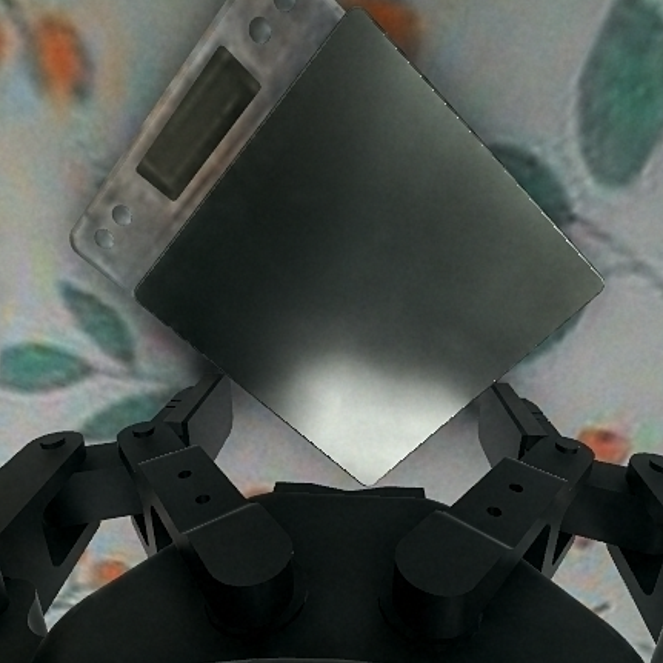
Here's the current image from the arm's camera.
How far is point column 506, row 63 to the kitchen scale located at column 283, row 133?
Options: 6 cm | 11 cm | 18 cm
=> 6 cm
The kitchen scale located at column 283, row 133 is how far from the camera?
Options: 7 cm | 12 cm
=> 12 cm
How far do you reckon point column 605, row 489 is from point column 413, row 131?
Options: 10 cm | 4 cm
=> 10 cm
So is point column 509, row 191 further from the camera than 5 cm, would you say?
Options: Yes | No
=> Yes
